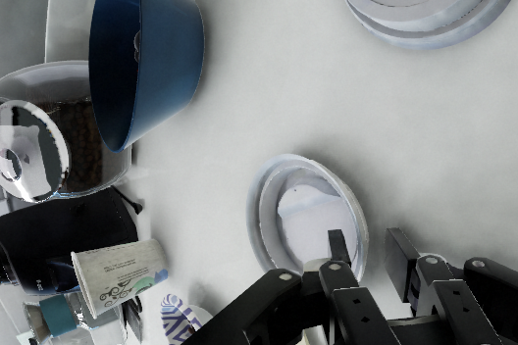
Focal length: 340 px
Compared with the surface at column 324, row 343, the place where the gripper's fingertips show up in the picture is higher.
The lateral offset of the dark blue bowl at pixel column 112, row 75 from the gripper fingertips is 22.9 cm to the left.
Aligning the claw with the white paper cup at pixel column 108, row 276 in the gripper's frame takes 25.9 cm to the left and 11.4 cm down.
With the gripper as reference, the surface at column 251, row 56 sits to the left.
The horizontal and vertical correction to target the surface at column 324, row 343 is 1.5 cm to the left and 9.3 cm down.
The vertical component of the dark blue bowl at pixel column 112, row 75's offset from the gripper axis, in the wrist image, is 11.2 cm up.
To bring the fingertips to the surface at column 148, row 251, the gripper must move 22.4 cm to the left, 10.5 cm down and 21.6 cm forward.
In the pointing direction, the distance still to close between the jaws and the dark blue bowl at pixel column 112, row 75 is 18.4 cm.
